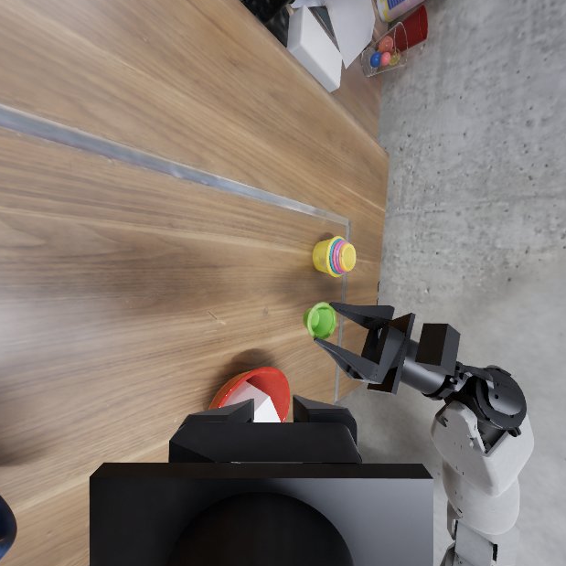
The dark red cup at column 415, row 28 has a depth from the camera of 63.8 centimeters.
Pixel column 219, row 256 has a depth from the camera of 35.9 centimeters.
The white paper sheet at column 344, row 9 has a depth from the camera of 59.4 centimeters.
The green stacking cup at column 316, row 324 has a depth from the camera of 35.2 centimeters.
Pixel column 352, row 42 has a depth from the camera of 63.6 centimeters.
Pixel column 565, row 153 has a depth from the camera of 52.1 centimeters.
